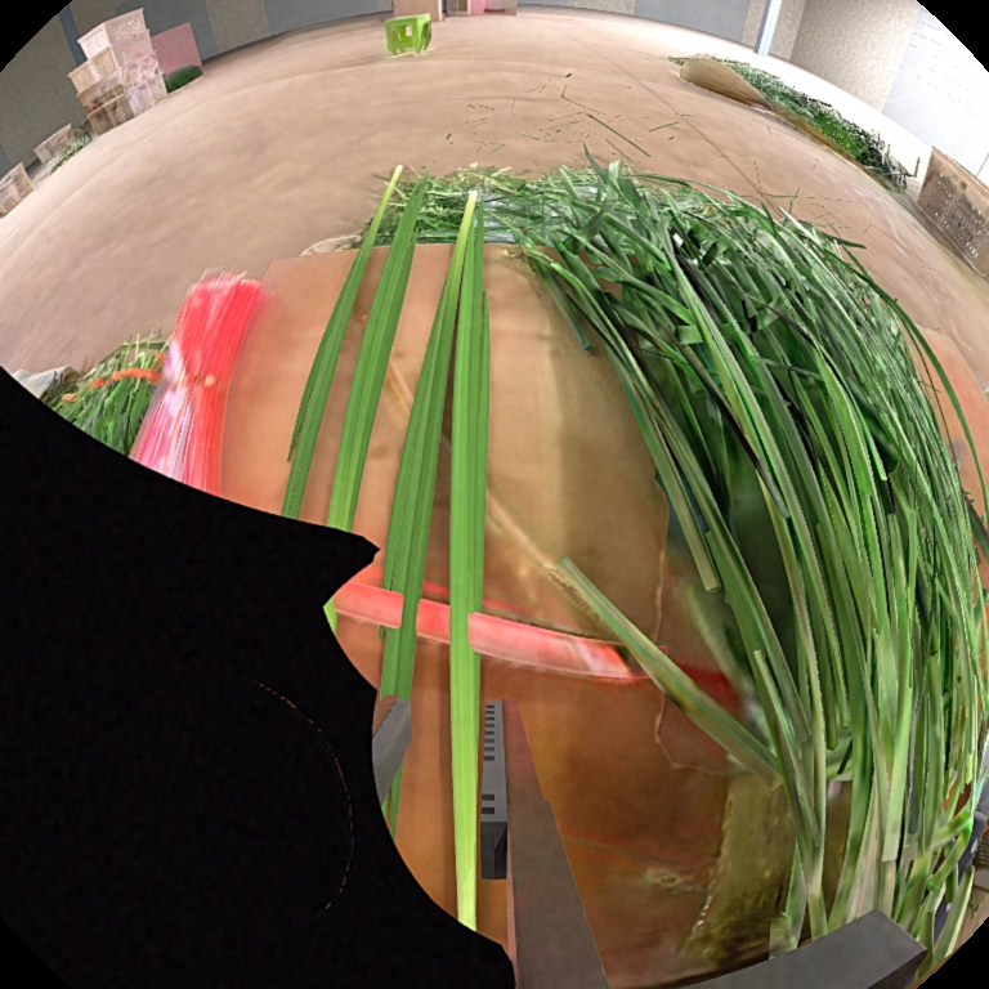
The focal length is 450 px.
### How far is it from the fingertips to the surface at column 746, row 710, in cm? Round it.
9 centimetres

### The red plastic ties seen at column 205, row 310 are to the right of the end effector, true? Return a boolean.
False

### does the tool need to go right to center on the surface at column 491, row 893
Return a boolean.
True

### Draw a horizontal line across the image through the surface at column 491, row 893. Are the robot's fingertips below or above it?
Above

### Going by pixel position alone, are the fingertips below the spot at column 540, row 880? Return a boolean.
False

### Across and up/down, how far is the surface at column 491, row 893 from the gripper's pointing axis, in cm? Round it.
1 centimetre to the right / 7 centimetres down

